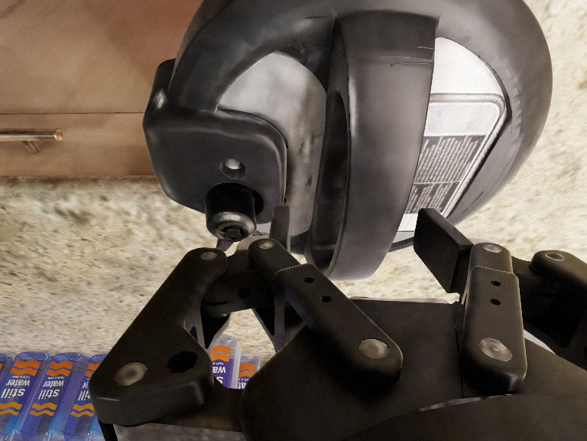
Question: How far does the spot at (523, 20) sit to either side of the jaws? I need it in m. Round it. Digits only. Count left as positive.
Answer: -0.07

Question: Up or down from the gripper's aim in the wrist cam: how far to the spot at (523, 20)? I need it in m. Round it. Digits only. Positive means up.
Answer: 0.09

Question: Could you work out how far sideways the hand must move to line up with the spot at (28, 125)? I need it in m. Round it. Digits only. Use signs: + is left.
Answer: 0.33

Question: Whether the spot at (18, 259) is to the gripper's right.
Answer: No

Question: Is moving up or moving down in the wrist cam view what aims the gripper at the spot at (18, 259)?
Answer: down

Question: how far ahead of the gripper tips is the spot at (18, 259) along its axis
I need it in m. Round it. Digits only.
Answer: 0.18

